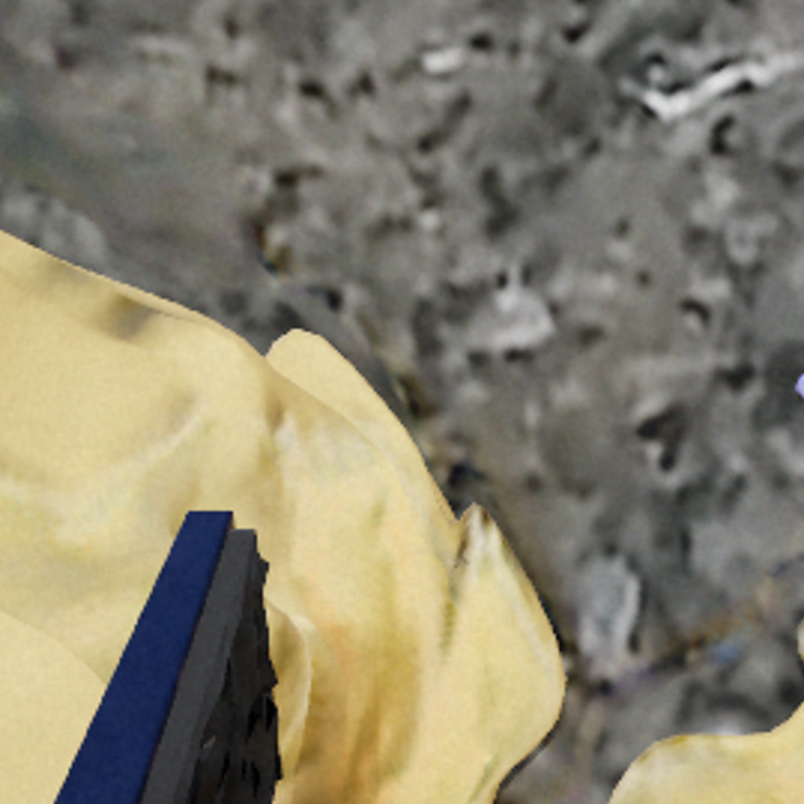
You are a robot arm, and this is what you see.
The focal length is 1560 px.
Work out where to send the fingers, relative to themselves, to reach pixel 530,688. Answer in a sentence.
Expressed in the hand's own frame, the displacement to pixel 530,688 is 0.3 inches left, 1.8 inches down and 2.0 inches forward.
